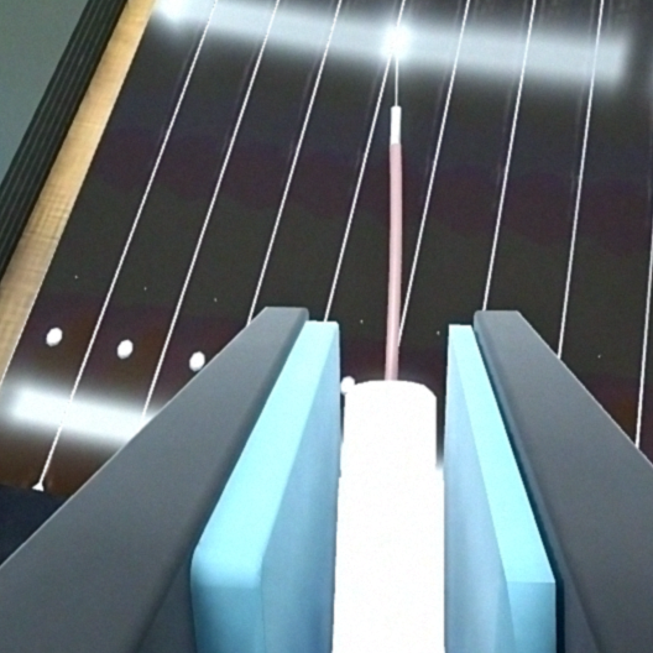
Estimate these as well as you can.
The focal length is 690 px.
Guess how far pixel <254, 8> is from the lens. around 153 millimeters
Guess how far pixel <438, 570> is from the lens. around 63 millimeters
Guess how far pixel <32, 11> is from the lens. around 150 millimeters
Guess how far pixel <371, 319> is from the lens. around 119 millimeters
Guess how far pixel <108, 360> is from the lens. around 123 millimeters
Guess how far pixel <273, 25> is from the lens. around 150 millimeters
